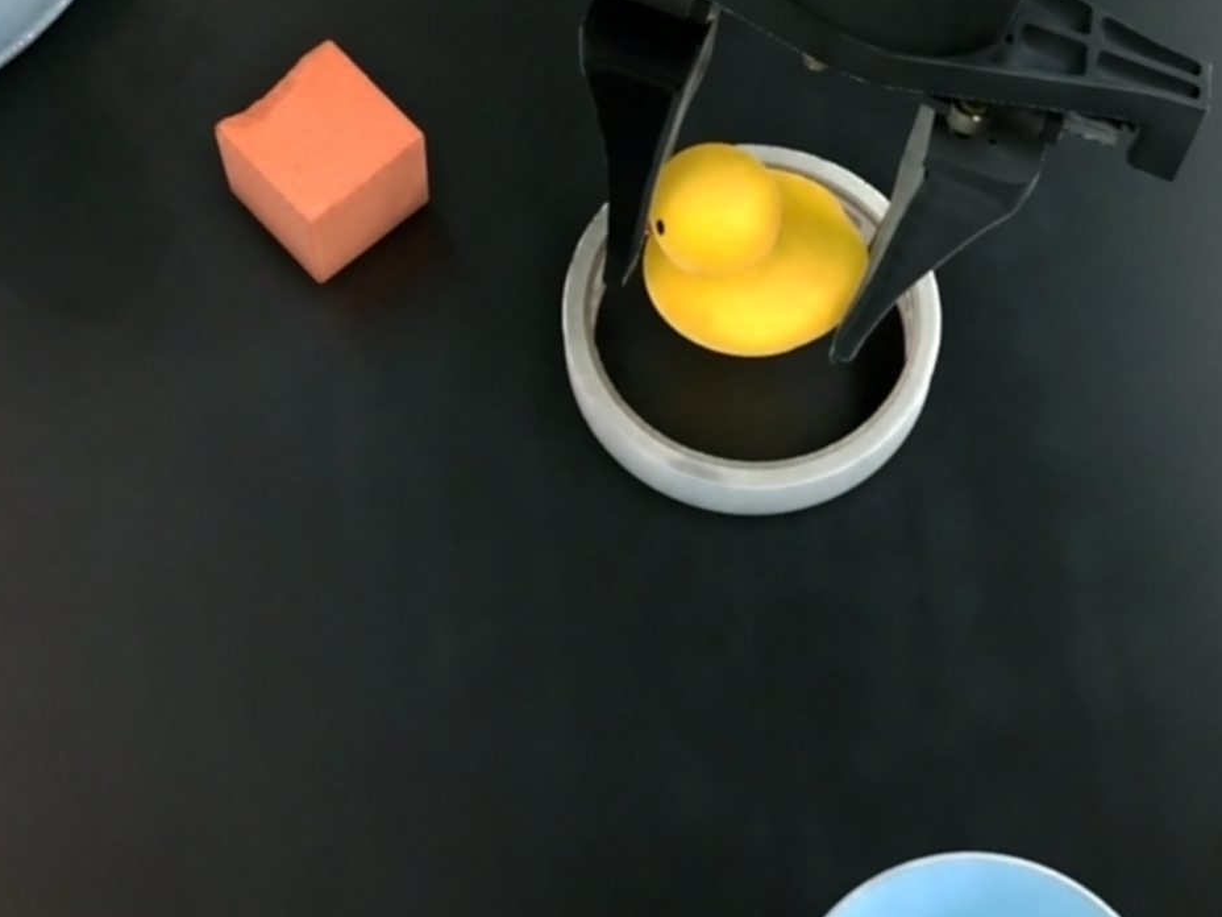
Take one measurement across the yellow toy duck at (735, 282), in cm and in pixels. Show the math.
True size ≈ 4.5 cm
Endpoints: (707, 346), (785, 171)
Apparent size = √((785 - 707)² + (346 - 171)²) = 192 px
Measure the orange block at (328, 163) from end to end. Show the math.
True size ≈ 4.4 cm
Endpoints: (271, 91), (384, 234)
Apparent size = √((384 - 271)² + (234 - 91)²) = 182 px
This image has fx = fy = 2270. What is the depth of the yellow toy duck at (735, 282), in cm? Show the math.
Depth = focal length × true size / apparent size = 2270 × 4.5 / 192 = 53.2 cm
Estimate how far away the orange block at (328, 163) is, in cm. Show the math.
Depth = focal length × true size / apparent size = 2270 × 4.4 / 182 = 54.9 cm
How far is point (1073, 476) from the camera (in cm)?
54.5
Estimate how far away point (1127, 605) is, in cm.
53.3
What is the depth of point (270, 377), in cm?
54.2
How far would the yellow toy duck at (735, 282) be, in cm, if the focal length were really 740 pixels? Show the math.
Depth = focal length × true size / apparent size = 740 × 4.5 / 192 = 17.3 cm
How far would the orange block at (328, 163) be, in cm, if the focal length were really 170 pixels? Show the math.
Depth = focal length × true size / apparent size = 170 × 4.4 / 182 = 4.1 cm
